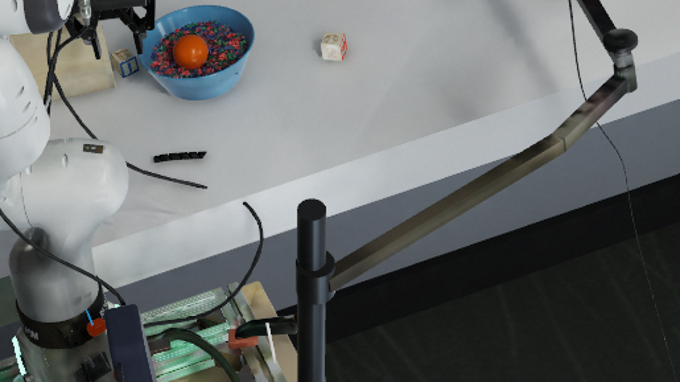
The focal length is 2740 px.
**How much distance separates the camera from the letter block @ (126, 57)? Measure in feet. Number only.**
13.5

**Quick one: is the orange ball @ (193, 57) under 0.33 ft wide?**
Yes

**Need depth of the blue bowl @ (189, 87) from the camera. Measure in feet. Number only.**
13.1

